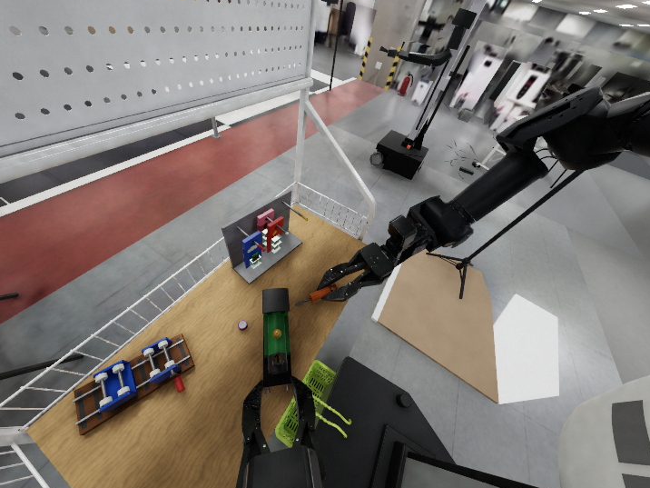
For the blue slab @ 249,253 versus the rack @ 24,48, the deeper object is the blue slab.
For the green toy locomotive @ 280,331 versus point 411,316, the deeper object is point 411,316.
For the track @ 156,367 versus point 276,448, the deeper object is point 276,448.
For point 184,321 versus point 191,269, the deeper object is point 191,269.
